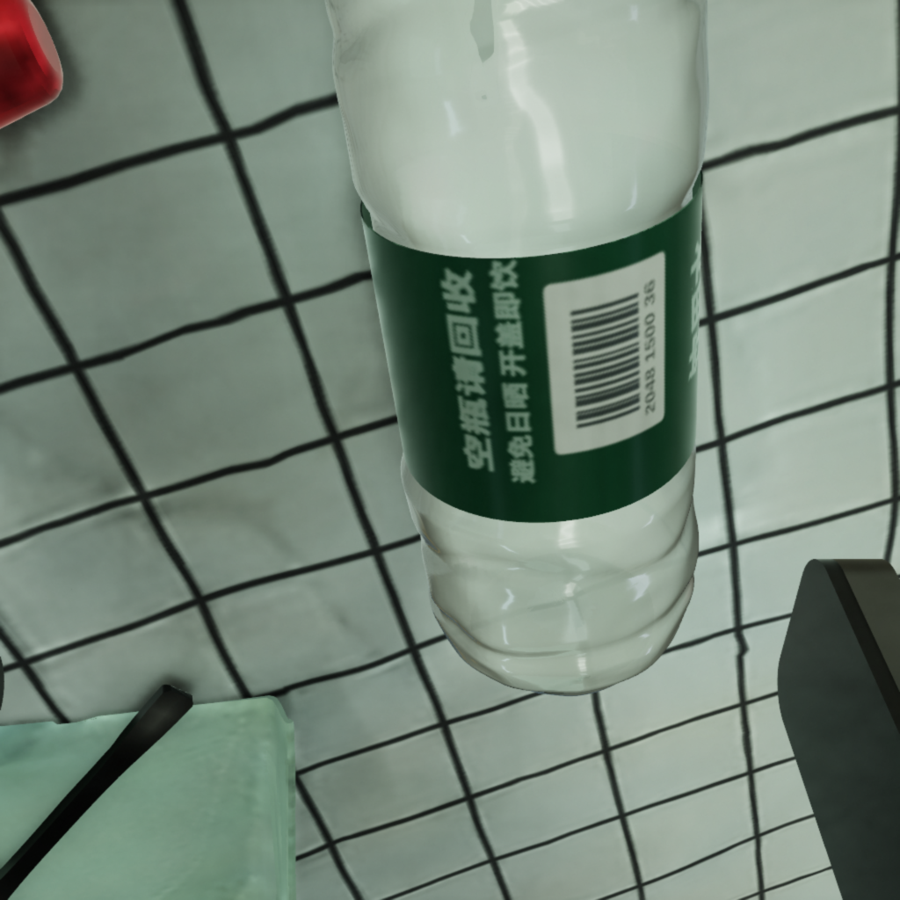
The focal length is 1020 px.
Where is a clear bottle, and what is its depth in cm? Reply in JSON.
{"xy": [492, 105], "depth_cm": 14.4}
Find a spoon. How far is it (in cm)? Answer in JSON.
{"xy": [134, 737], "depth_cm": 27.2}
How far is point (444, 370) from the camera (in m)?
0.176
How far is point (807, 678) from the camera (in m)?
0.103
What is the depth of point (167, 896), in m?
0.318
